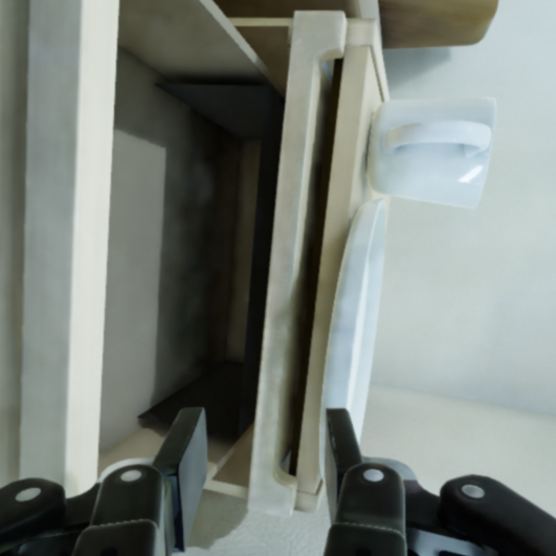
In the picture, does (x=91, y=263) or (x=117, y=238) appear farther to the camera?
(x=117, y=238)

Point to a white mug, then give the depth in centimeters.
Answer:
(419, 143), 39.3 centimeters

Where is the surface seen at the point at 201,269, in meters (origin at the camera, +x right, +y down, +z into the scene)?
(-0.086, -0.009, 0.549)

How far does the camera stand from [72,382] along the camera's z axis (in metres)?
0.173

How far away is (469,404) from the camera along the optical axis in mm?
1022

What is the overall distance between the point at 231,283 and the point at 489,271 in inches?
25.30

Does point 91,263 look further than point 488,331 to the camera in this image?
No

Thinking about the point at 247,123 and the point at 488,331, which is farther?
the point at 488,331

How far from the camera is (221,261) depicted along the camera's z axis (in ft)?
1.983

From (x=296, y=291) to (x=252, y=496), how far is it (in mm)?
172

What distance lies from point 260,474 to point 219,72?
13.00 inches

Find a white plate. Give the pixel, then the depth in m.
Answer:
(360, 281), 0.323 m

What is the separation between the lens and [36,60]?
165mm

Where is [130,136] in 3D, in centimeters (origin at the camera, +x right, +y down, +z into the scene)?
(-11.6, -11.1, 39.1)

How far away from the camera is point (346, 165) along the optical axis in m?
0.372

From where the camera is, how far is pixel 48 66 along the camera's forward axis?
16.4cm

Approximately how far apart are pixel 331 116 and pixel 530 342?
848 millimetres

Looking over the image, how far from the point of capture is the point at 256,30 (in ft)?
1.343

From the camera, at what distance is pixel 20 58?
0.180 m
